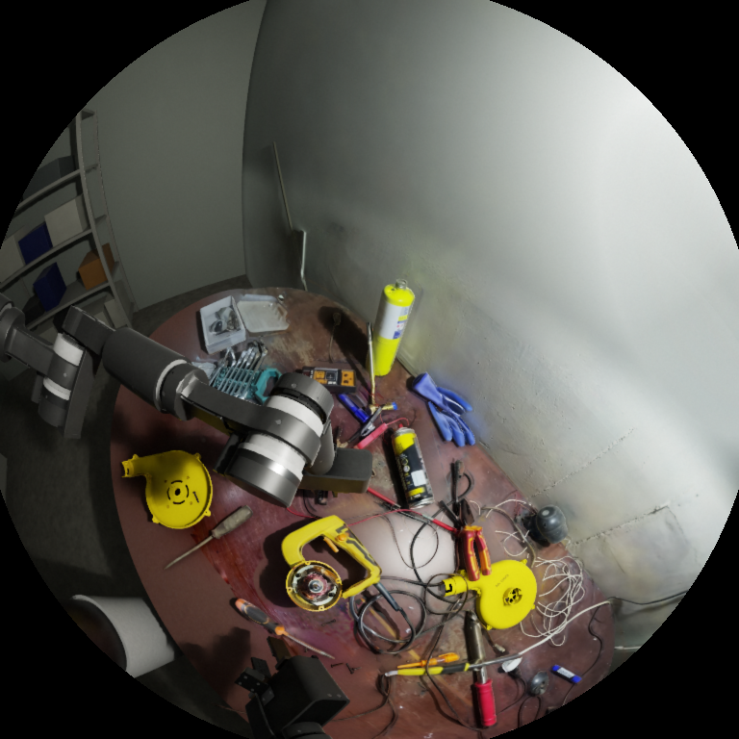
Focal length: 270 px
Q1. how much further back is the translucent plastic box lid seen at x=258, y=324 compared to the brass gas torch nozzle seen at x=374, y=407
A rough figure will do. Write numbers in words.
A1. thirteen centimetres

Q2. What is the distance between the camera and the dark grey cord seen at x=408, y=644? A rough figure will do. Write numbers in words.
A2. twenty-seven centimetres

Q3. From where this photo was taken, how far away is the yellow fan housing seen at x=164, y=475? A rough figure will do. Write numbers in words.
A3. forty centimetres

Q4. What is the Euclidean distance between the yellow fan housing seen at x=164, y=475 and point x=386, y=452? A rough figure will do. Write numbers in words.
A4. forty-eight centimetres

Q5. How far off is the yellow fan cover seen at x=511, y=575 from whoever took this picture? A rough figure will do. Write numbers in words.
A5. thirty-seven centimetres

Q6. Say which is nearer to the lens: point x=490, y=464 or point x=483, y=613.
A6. point x=483, y=613

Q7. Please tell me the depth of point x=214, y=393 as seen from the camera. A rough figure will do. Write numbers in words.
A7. twenty centimetres

